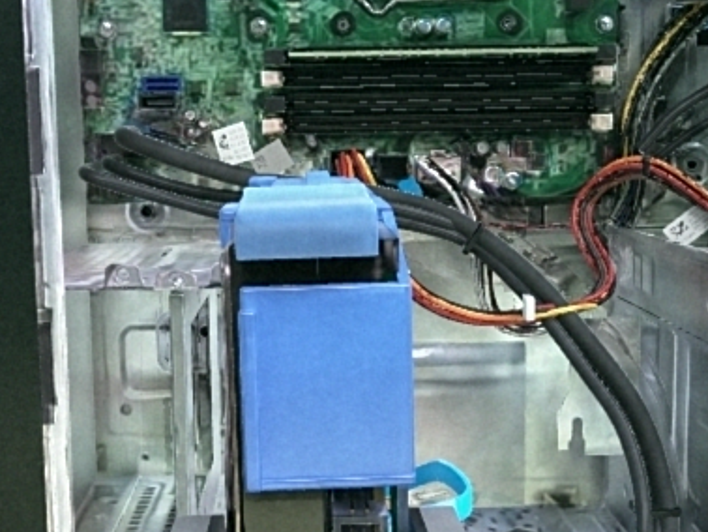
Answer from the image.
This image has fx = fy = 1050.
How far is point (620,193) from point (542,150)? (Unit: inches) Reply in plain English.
Roughly 1.6 inches in a straight line.
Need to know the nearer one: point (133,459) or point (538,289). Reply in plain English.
point (538,289)
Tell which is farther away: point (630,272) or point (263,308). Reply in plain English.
Point (630,272) is farther.
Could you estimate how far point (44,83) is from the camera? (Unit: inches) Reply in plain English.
Maybe 13.0 inches.
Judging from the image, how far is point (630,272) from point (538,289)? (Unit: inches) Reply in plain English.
Around 2.8 inches, point to point.
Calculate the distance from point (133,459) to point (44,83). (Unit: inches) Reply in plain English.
About 9.2 inches.
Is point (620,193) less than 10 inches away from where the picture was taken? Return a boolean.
False
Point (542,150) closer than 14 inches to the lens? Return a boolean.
False
